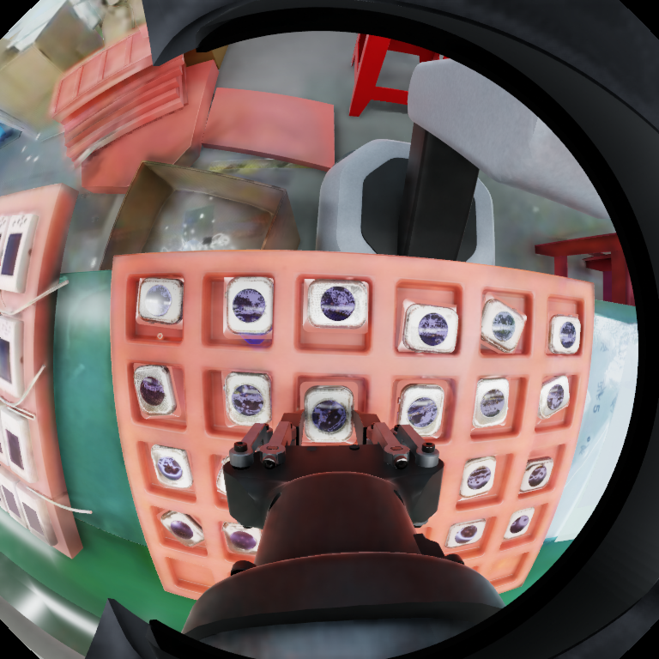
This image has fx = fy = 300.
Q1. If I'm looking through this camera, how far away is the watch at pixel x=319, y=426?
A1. around 22.2 cm

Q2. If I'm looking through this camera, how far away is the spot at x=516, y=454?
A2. around 23.3 cm

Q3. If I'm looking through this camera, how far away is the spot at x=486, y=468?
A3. around 23.5 cm

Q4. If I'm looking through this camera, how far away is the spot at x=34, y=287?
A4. around 21.0 cm

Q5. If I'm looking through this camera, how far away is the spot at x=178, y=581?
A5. around 24.0 cm

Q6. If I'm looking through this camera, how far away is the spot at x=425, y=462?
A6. around 11.0 cm

